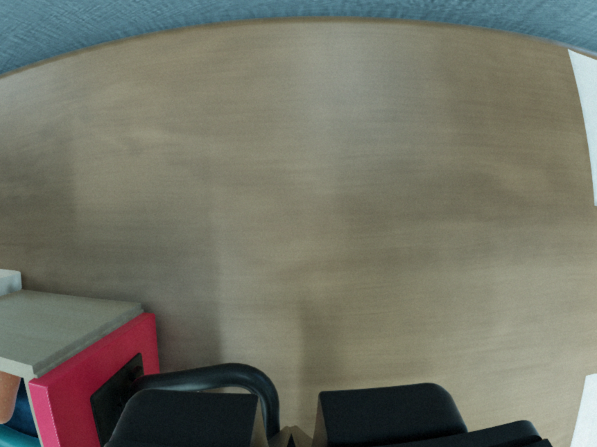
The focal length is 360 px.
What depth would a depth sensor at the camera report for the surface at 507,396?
Roughly 16.4 cm from the viewpoint.
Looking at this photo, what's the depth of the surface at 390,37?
15.9 cm from the camera.
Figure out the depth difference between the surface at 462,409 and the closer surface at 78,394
Depth difference is 7.1 cm.
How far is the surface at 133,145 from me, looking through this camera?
Maybe 16.3 cm.
